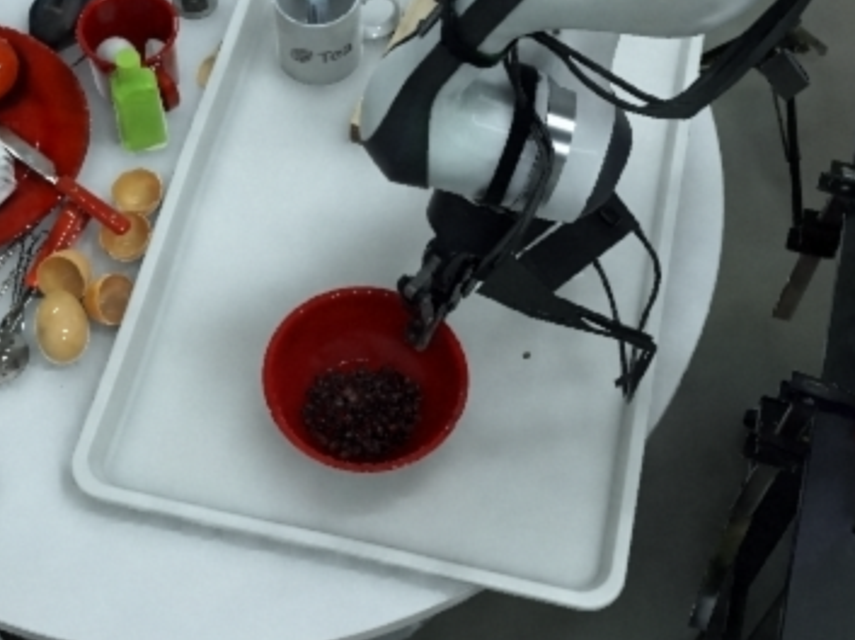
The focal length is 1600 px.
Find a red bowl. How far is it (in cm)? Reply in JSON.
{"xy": [320, 330], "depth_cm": 132.1}
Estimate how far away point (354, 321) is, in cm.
132.9
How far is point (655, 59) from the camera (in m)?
1.557
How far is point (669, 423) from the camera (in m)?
2.134
